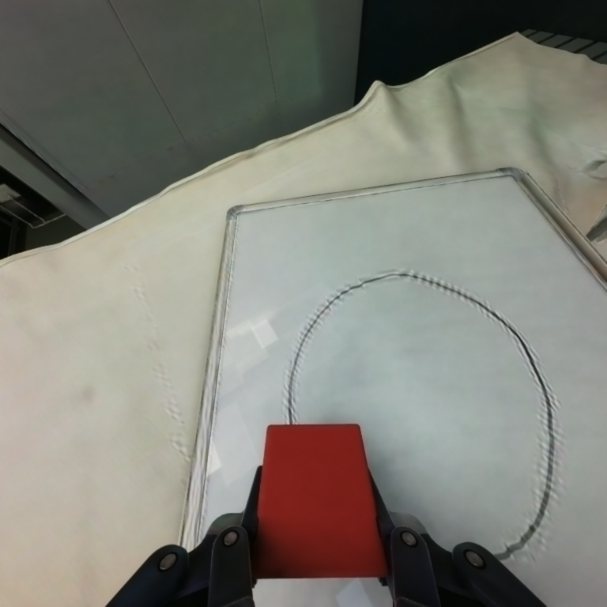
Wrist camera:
Need depth of the red cube located at <332, 503> from the camera. (in millimeters)
88
How far does pixel <35, 351> lie from the point of view of this shot, in millimeters?
249
Depth of pixel <378, 334> from the viewer, in millimeters?
199
What's the length of the vector from the red cube located at <332, 503> to pixel <574, 498>, in millimeters?
178
Pixel <164, 530> or pixel <108, 446>: which one is farther away from the camera?
pixel <108, 446>
